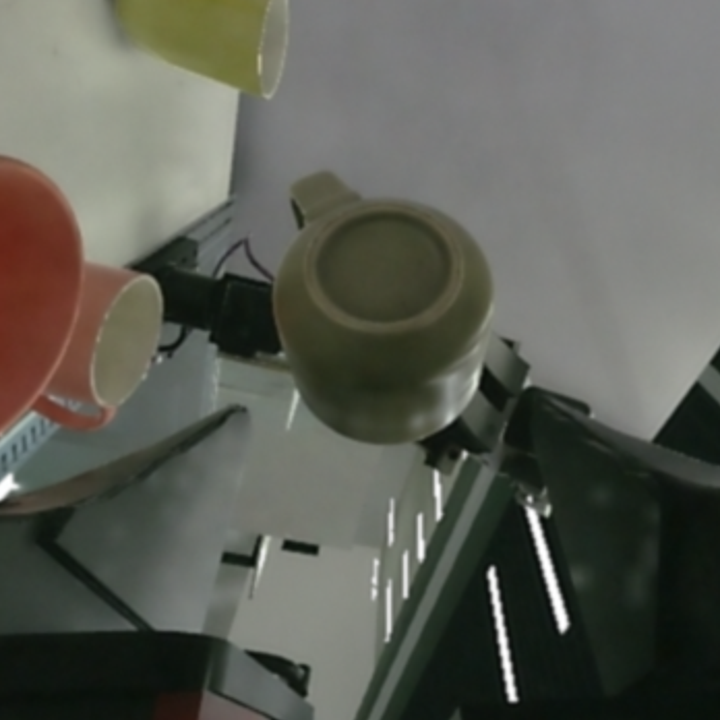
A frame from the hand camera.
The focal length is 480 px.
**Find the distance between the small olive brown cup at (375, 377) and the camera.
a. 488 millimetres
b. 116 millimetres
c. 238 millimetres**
b.

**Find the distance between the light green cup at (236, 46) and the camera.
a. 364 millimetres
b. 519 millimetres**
a.

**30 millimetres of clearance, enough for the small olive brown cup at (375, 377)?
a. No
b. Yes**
a.

